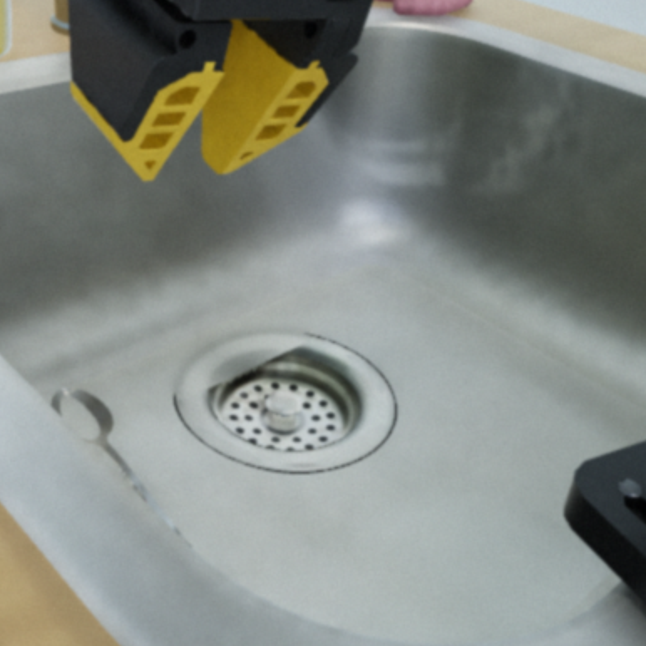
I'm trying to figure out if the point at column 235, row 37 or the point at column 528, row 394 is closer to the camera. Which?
point at column 235, row 37

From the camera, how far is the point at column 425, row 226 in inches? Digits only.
24.8

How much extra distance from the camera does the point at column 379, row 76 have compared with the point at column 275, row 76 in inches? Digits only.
11.3

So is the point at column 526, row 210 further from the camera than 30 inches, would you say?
No

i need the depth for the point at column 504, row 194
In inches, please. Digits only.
22.9

